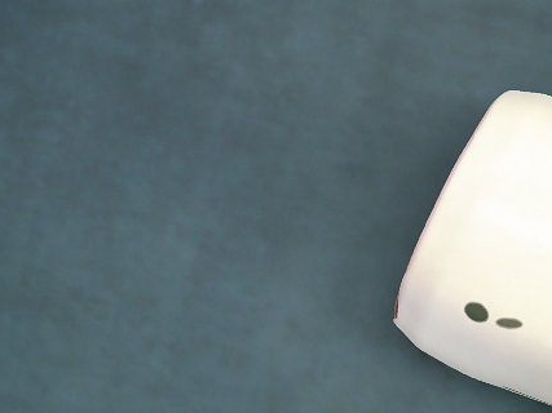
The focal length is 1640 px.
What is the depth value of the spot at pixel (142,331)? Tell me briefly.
Approximately 41.1 centimeters.
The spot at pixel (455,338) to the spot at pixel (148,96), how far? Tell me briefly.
They're about 11.5 centimeters apart.
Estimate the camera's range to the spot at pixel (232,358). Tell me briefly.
40.7 centimeters from the camera.
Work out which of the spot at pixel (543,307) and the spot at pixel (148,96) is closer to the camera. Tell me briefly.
Closer: the spot at pixel (543,307)
